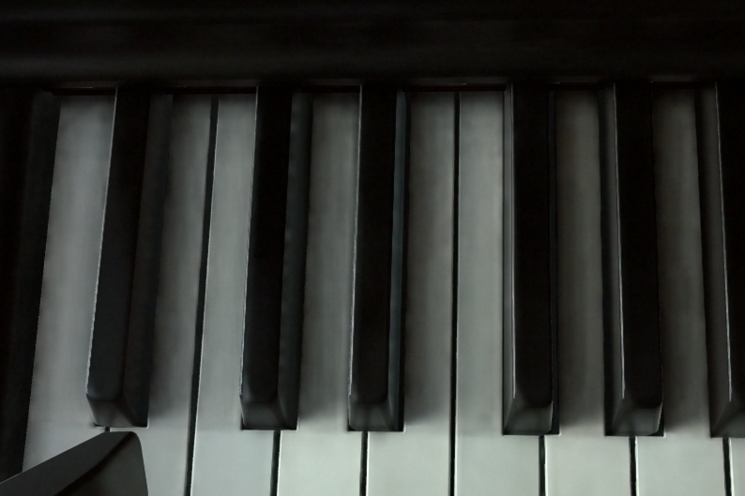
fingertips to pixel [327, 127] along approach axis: 166 mm
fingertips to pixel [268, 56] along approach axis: 154 mm
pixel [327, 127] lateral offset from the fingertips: left: 32 mm
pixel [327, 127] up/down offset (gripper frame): up: 16 mm
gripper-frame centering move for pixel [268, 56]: left: 46 mm / up: 36 mm
